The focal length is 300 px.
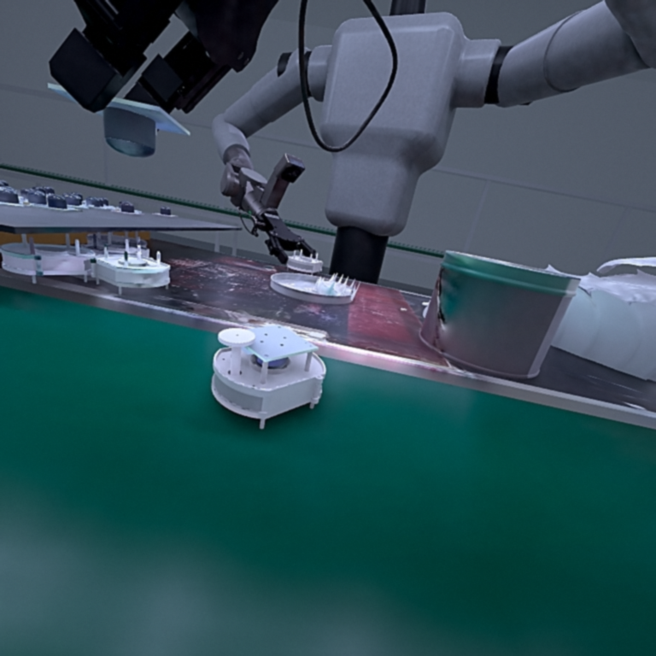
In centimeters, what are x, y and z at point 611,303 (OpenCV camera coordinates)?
(35.7, -3.1, 38.4)

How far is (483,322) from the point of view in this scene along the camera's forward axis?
286 mm

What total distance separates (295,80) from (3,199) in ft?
2.013

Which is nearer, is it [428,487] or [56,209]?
[428,487]

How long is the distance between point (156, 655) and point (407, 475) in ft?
0.402

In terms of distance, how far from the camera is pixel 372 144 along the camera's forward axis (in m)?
0.618

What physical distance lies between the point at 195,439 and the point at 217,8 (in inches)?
7.68

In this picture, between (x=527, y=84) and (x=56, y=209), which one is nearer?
(x=56, y=209)

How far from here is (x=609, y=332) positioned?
385 millimetres

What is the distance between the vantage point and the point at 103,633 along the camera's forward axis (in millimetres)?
87

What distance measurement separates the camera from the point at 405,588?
112 mm

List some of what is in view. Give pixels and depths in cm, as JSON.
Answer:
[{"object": "dark gray sheet", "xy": [38, 222], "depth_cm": 29.3}]

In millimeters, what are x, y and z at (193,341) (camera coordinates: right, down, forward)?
(-118, 12, 268)

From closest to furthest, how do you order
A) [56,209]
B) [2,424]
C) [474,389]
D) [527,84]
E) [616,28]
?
[2,424] → [474,389] → [616,28] → [56,209] → [527,84]

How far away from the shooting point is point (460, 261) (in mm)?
298

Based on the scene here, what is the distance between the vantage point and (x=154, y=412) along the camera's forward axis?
174mm

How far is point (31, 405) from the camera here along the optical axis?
0.162m

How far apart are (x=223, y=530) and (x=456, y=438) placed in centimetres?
15.4
